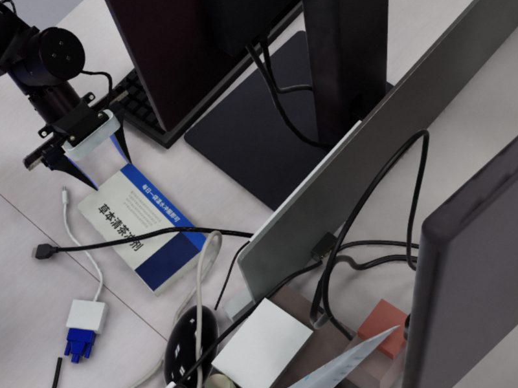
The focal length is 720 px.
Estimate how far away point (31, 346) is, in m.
0.937
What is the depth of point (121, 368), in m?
0.897
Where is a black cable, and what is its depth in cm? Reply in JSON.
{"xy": [45, 249], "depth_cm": 98.3}
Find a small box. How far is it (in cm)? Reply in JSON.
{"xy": [263, 363], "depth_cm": 79.1}
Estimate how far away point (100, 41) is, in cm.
116.0
